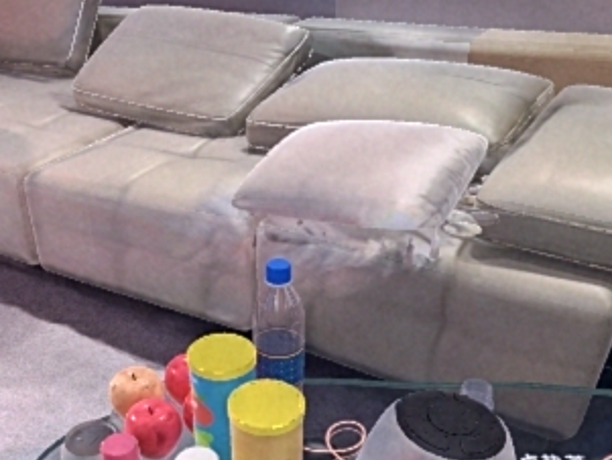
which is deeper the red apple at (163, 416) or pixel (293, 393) the red apple at (163, 416)
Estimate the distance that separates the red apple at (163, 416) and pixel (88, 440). 126 mm
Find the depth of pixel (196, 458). 614 mm
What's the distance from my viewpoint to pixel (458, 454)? 425 mm
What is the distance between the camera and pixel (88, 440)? 694 mm
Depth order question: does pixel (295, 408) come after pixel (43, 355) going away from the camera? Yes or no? no
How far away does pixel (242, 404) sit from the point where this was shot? 639 mm
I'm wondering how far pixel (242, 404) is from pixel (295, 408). 49 mm
